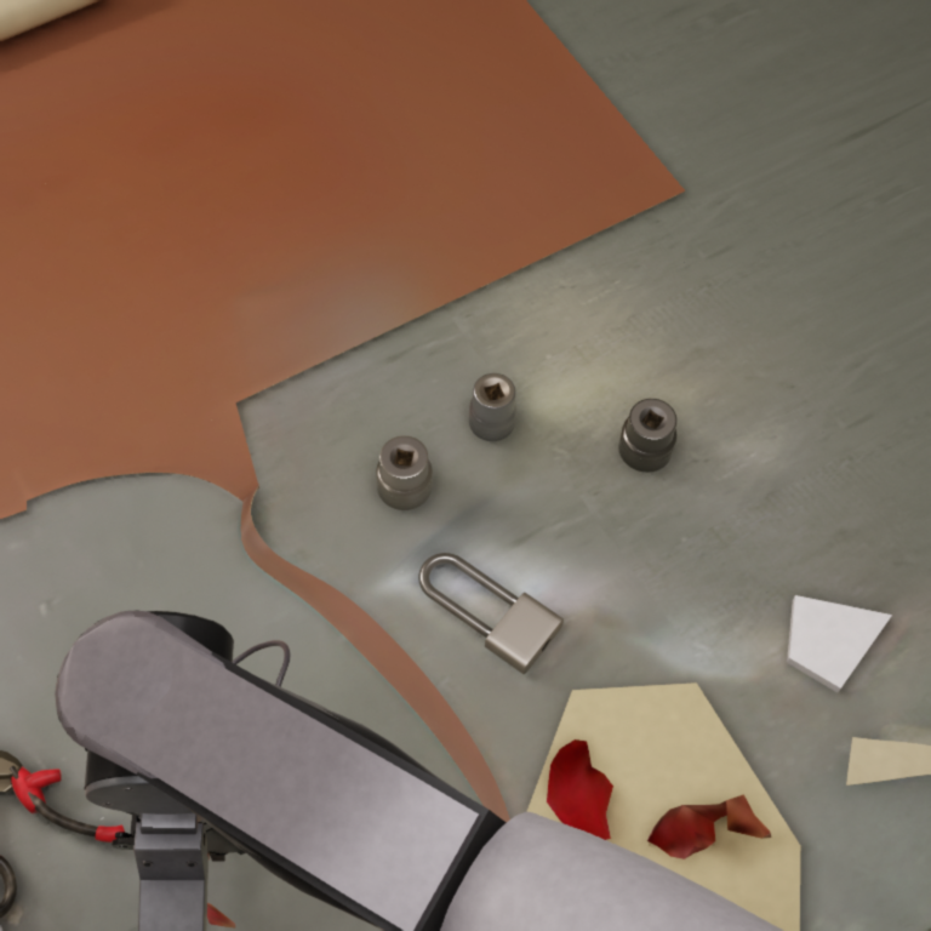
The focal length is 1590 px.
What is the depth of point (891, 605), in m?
1.13
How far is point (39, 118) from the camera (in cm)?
132.5
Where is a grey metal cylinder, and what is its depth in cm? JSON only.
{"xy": [395, 461], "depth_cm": 113.5}
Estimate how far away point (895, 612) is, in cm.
112.8
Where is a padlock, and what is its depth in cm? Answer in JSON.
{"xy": [521, 645], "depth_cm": 109.1}
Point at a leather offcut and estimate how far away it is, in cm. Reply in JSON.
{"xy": [589, 792], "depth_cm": 104.6}
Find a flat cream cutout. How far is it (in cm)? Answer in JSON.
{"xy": [864, 770], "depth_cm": 107.1}
